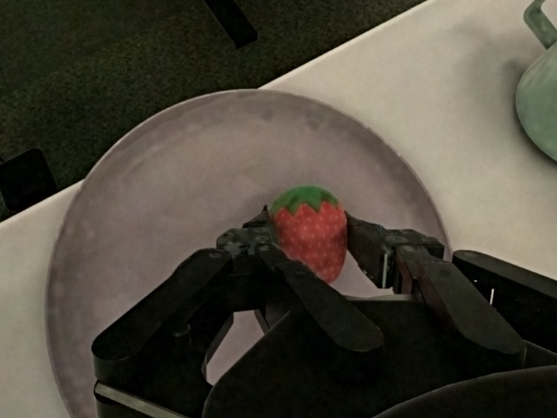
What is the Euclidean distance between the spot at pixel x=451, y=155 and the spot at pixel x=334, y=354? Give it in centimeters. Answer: 23.7
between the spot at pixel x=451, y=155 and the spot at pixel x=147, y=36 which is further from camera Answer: spot at pixel x=147, y=36
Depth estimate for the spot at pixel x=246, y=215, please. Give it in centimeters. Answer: 21.7
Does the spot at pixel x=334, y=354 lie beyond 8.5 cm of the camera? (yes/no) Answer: no
